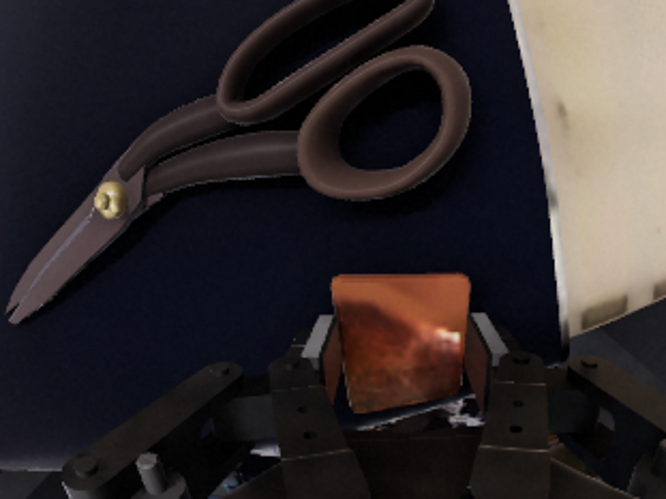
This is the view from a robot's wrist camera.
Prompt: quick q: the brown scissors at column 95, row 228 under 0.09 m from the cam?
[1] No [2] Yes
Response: [1] No

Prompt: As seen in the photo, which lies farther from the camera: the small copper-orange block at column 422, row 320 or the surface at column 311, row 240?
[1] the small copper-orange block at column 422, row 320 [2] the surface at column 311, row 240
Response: [2] the surface at column 311, row 240

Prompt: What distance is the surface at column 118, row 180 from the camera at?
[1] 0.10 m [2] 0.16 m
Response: [2] 0.16 m

